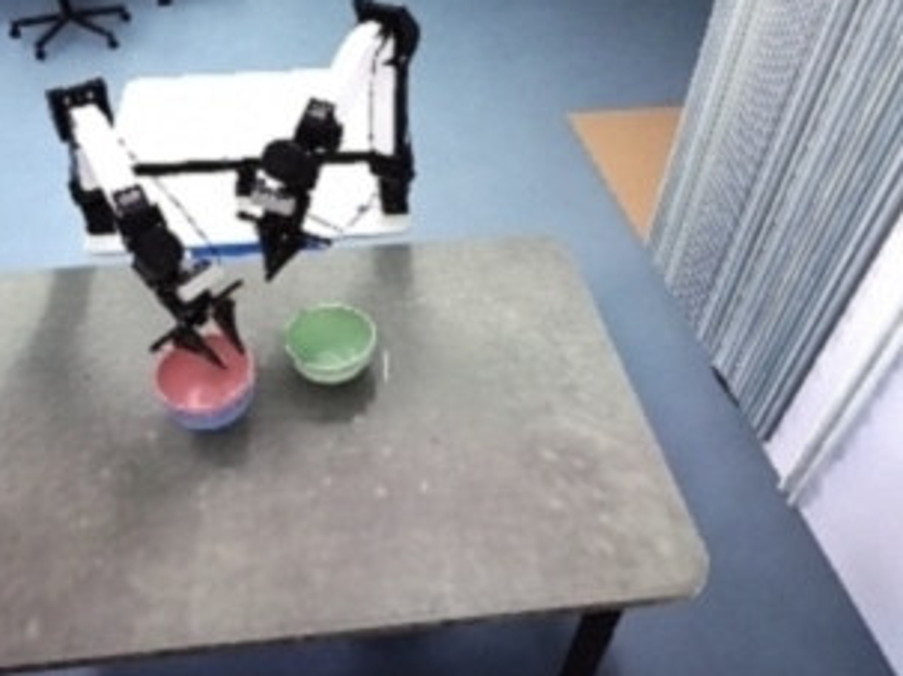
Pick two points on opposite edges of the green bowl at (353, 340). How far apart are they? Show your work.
Real size ≈ 15.2 cm
Edges: (283, 342), (375, 342)
Apparent size = 375 - 283 = 92 px
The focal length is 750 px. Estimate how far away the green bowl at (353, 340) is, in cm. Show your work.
Distance = focal length × real size / apparent size = 750 × 15.2 / 92 = 123.9 cm
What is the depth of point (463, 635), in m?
1.68
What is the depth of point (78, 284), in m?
1.42
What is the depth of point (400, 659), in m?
1.65
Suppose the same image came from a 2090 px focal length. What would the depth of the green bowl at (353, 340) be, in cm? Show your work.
Distance = focal length × real size / apparent size = 2090 × 15.2 / 92 = 345.3 cm
